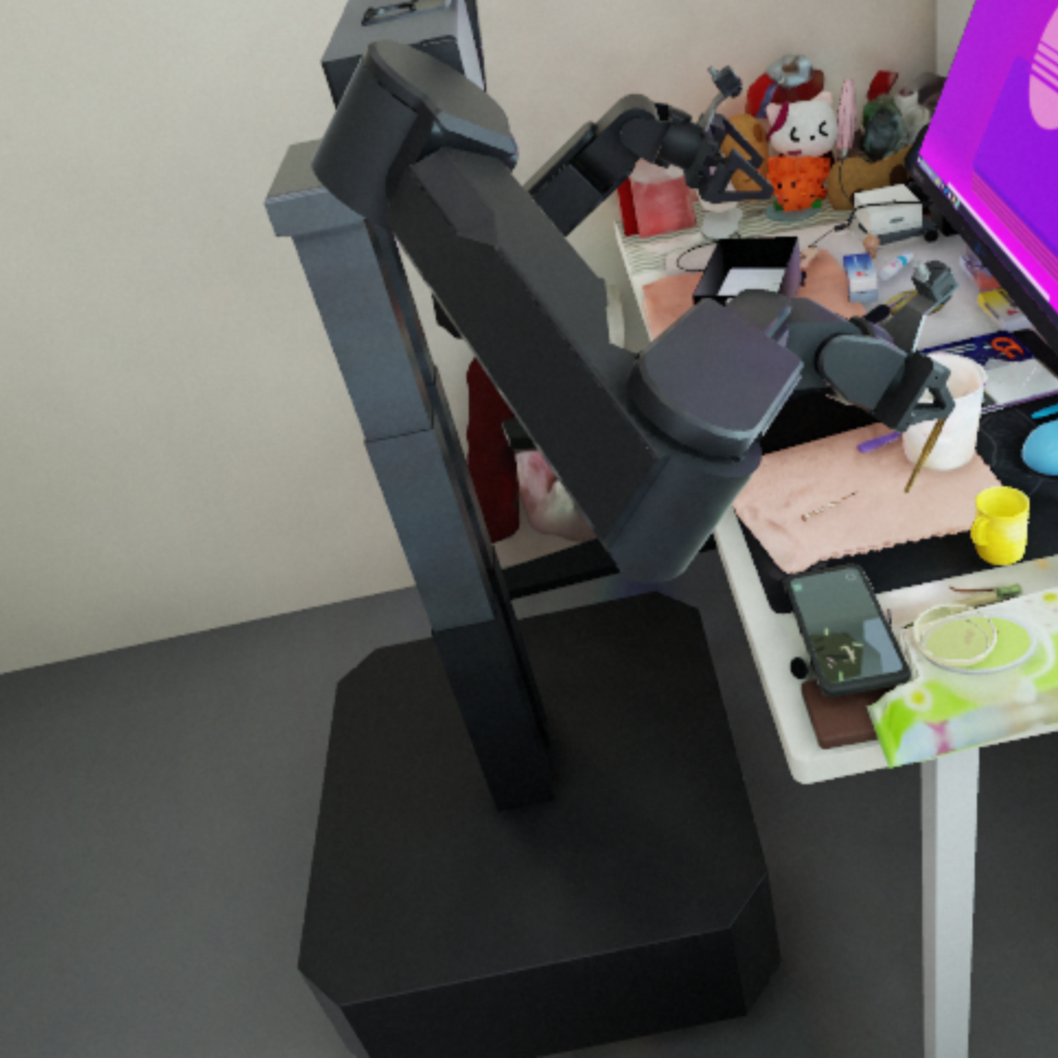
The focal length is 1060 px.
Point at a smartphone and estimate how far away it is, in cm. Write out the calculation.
Location: (833, 625)
Endpoints: (804, 644), (884, 616)
Size in the image = √((884 - 804)² + (644 - 616)²) = 85 px
Physical size ≈ 8.0 cm
Depth = focal length · physical size / size in the image = 1060 · 8.0 / 85 = 99.8 cm
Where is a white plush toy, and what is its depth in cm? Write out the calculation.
Location: (805, 125)
Endpoints: (769, 130), (836, 130)
Size in the image = 836 - 769 = 67 px
Physical size ≈ 10.7 cm
Depth = focal length · physical size / size in the image = 1060 · 10.7 / 67 = 169.3 cm
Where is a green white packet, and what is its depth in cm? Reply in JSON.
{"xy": [1048, 653], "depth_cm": 88.5}
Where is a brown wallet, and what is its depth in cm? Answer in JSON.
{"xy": [837, 726], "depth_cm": 88.4}
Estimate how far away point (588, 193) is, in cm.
131.9
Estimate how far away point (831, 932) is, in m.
1.50
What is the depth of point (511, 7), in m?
1.67
